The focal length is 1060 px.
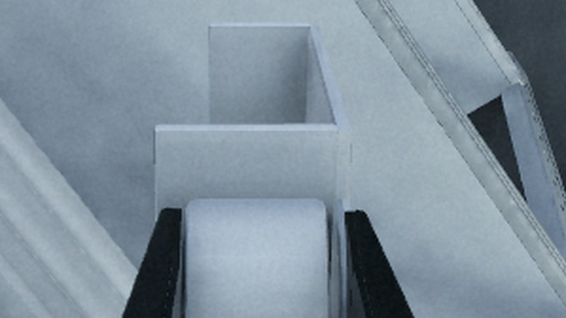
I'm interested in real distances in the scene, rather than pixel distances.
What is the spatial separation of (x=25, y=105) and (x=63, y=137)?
0.041m

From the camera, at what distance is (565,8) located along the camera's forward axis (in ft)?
4.908

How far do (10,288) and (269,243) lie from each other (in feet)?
0.312

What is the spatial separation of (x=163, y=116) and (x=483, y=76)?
659mm

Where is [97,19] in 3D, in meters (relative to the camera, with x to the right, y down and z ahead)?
(-0.148, -0.111, 0.838)

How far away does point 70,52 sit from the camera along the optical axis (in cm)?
85.2

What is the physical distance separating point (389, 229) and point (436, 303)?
0.079 meters

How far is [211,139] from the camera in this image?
0.539 ft

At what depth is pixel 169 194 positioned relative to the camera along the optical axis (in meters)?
0.168

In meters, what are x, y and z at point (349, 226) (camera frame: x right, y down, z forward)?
(0.010, 0.010, 0.160)

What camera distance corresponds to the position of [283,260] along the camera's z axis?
161mm

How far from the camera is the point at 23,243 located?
247mm

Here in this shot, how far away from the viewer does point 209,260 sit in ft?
0.527

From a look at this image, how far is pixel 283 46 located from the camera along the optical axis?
218 millimetres

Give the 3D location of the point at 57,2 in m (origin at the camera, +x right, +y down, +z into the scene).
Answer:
(-0.180, -0.124, 0.836)

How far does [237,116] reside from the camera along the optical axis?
224 mm

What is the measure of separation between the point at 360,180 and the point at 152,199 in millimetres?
176
